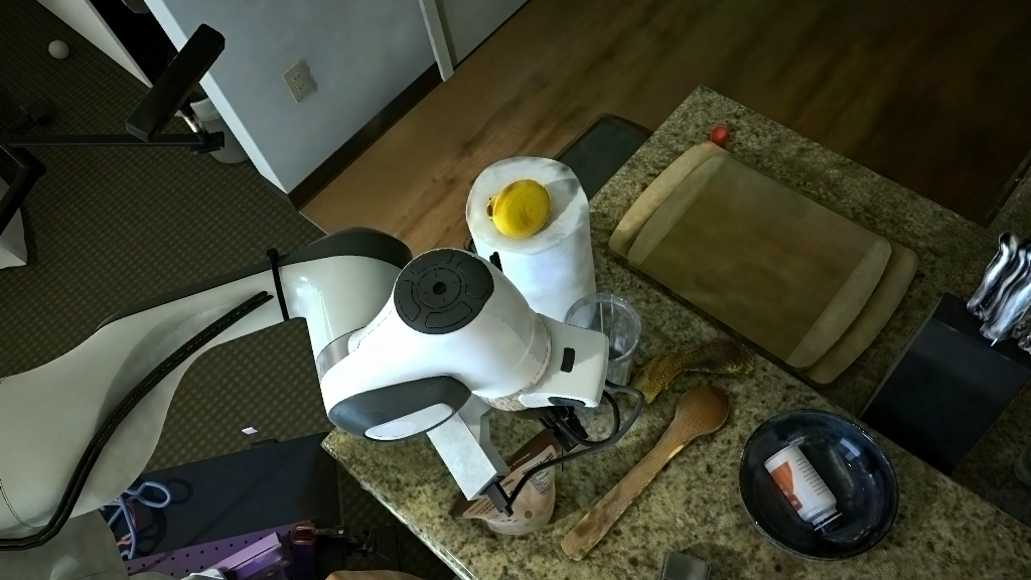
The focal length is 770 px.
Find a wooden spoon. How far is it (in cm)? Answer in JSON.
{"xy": [691, 415], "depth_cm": 105.6}
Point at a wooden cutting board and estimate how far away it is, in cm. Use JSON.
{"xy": [769, 239], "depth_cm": 127.6}
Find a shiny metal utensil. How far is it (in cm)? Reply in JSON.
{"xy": [1008, 314], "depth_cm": 92.8}
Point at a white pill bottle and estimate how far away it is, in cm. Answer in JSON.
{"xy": [794, 473], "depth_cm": 95.4}
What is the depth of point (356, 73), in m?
2.408
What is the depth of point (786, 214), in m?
1.294
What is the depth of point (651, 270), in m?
1.276
